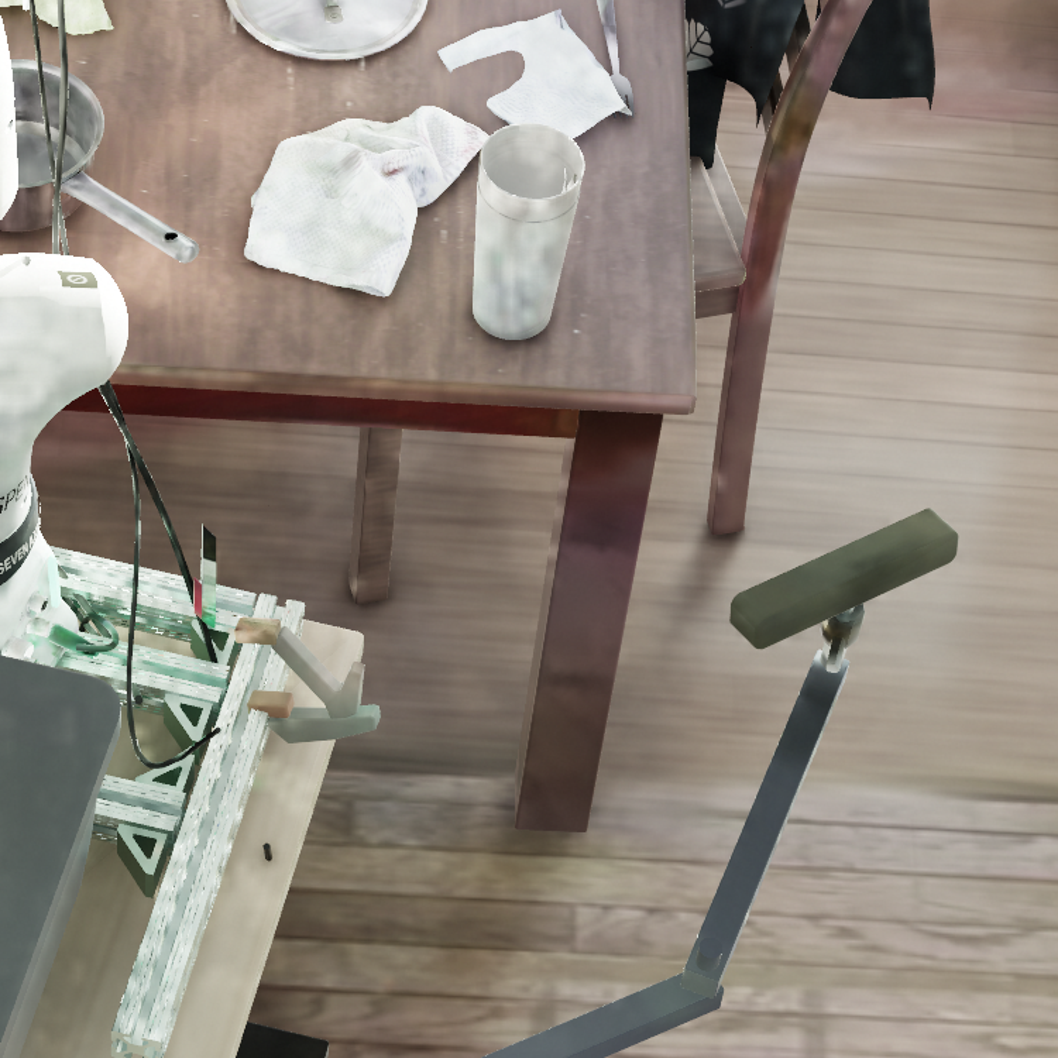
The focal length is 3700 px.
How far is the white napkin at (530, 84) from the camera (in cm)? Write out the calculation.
Real span ≈ 10.7 cm
Opposite edges: (490, 109), (589, 50)
Apparent span = √((589 − 490)² + (109 − 50)²) = 115 px
Depth = focal length × real span / apparent span = 3700 × 10.7 / 115 = 344.3 cm
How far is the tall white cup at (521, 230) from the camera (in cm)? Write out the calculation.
Real span ≈ 8.2 cm
Opposite edges: (475, 227), (569, 235)
Apparent span = √((569 − 475)² + (235 − 227)²) = 94 px
Depth = focal length × real span / apparent span = 3700 × 8.2 / 94 = 322.8 cm
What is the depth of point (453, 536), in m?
4.072
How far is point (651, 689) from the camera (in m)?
3.975
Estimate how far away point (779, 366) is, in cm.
428.5
